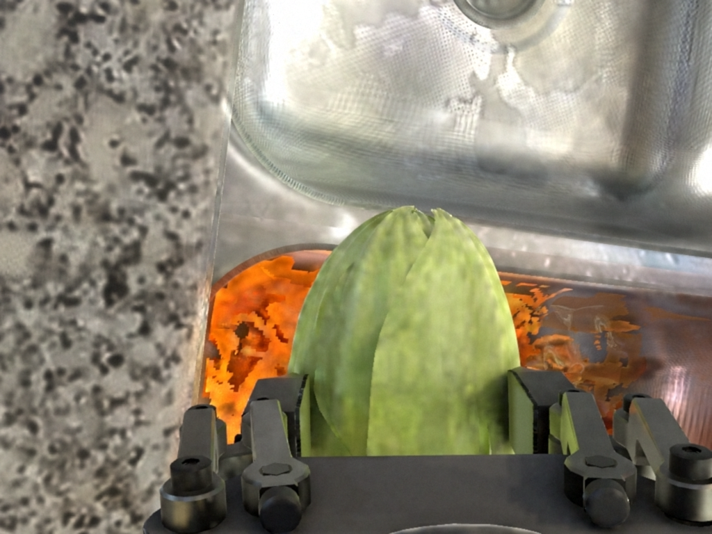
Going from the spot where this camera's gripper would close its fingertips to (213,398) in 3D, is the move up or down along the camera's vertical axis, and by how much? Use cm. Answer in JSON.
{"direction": "down", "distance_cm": 4.4}

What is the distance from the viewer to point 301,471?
0.122m

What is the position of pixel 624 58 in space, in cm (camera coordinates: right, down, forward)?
(18.2, -14.2, 51.9)

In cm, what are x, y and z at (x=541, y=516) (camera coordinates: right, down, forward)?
(2.9, 3.9, 11.9)

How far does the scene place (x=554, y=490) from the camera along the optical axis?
0.128 metres

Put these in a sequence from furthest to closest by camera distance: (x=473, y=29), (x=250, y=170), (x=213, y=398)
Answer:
(x=473, y=29)
(x=213, y=398)
(x=250, y=170)

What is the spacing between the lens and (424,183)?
47.1 centimetres

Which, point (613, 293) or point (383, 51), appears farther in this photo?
point (613, 293)

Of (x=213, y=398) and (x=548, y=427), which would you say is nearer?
(x=548, y=427)

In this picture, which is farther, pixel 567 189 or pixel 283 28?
pixel 567 189

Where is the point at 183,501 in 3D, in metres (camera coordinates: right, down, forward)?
(-0.026, 0.035, 0.114)

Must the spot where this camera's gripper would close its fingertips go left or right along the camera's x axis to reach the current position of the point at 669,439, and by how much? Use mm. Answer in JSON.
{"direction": "right", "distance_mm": 39}

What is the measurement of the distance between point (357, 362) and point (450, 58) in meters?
0.337

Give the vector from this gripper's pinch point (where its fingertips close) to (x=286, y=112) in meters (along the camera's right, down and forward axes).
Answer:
(-0.056, -0.126, 0.226)

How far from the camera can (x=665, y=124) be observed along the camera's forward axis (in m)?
0.524

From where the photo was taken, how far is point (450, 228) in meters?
0.209

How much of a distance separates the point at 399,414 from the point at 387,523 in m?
0.074

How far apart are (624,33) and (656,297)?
0.180 meters

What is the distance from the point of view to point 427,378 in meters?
0.192

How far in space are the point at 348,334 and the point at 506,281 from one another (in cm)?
29.3

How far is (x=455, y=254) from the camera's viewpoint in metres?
0.203

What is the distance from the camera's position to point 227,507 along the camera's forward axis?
12.3 centimetres

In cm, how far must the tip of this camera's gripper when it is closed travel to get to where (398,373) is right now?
4.3

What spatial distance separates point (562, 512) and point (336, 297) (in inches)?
3.84

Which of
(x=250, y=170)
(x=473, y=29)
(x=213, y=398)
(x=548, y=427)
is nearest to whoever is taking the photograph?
(x=548, y=427)

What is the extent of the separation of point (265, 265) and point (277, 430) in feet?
1.020

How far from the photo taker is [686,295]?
1.458ft
